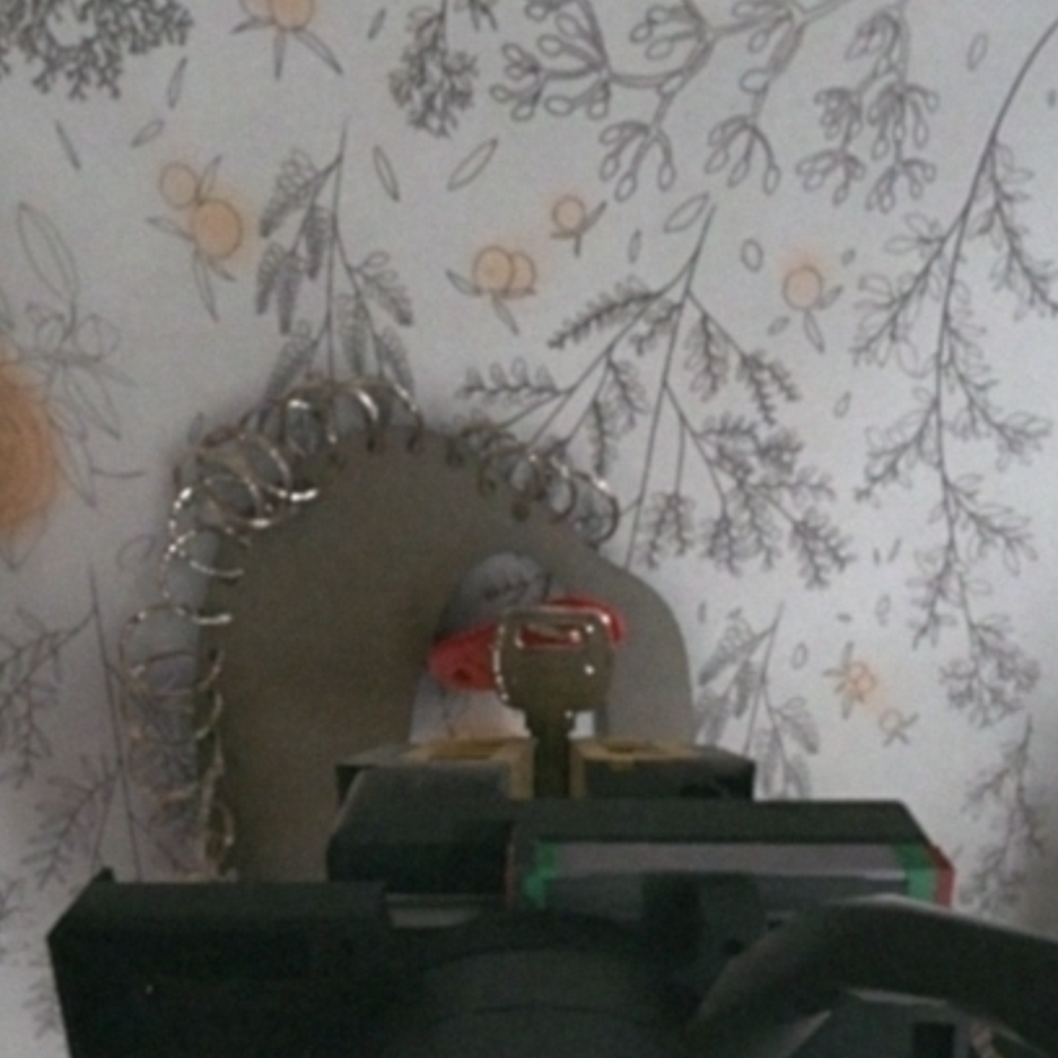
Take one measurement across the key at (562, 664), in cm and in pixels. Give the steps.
True span ≈ 3.0 cm
Edges: (512, 710), (617, 616)
Span in pixels = √((617 - 512)² + (710 - 616)²) = 141 px
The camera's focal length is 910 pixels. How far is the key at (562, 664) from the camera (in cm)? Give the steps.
Distance = focal length · true span / span in pixels = 910 · 3.0 / 141 = 19.4 cm
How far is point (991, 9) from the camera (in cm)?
19.3
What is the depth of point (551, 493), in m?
0.215
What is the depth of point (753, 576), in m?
0.222
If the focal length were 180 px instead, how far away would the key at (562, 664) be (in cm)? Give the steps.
Distance = focal length · true span / span in pixels = 180 · 3.0 / 141 = 3.8 cm
